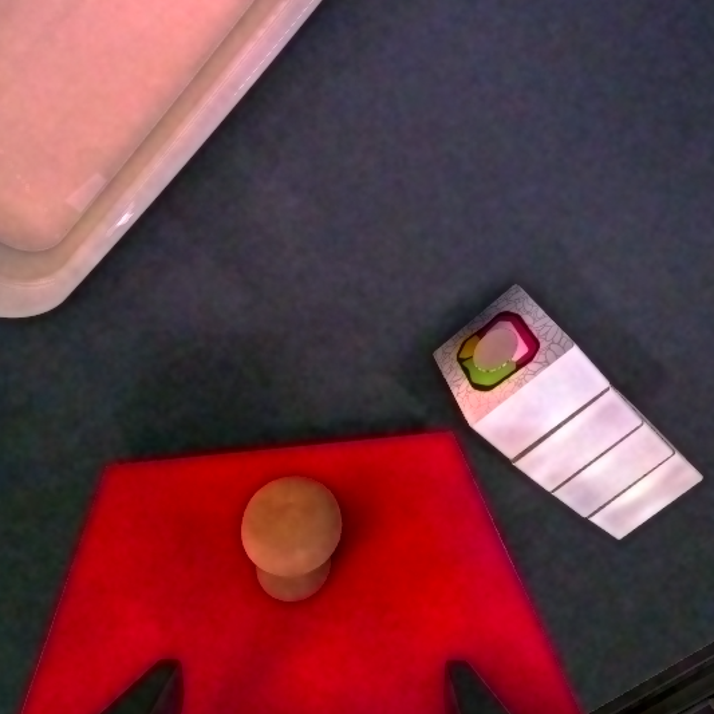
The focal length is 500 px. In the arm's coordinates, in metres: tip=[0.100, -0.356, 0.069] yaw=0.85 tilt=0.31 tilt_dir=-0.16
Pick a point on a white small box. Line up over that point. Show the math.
White small box: at (509, 365)
Going straight down, the gripper lands at: (305, 565)
Offset right in the image ≈ 0.064 m
Offset up in the image ≈ 0.020 m
Image right, in the arm's axes = (cos(yaw), sin(yaw)) = (cos(0.85), sin(0.85)) = (0.660, 0.751)
Image up, in the arm's axes = (-sin(yaw), cos(yaw)) = (-0.751, 0.660)
Move = offset right × image right + offset up × image up = 0.064 × (0.660, 0.751) + 0.020 × (-0.751, 0.660) = (0.027, 0.061) m
Target = tip + move = (0.100, -0.356) + (0.027, 0.061) = (0.127, -0.295) m
Distance to move = √(0.027² + 0.061²) = 0.067 m
Lined up to begin with (within 0.02 m)? 0.067 ≥ 0.02, so no
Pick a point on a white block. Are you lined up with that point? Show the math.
White block: at (551, 468)
Going straight down, the gripper lands at: (305, 565)
Offset right in the image ≈ 0.078 m
Offset up in the image ≈ -0.014 m (measured in the arm's xy plane; from this camera angle, the point appears above the landing spot)
Image right, in the arm's axes = (cos(yaw), sin(yaw)) = (cos(0.85), sin(0.85)) = (0.660, 0.751)
Image up, in the arm's axes = (-sin(yaw), cos(yaw)) = (-0.751, 0.660)
Move = offset right × image right + offset up × image up = 0.078 × (0.660, 0.751) + (-0.014) × (-0.751, 0.660) = (0.062, 0.049) m
Target = tip + move = (0.100, -0.356) + (0.062, 0.049) = (0.162, -0.307) m
Distance to move = √(0.062² + 0.049²) = 0.079 m
Lined up (within 0.02 m)? 0.079 ≥ 0.02, so no
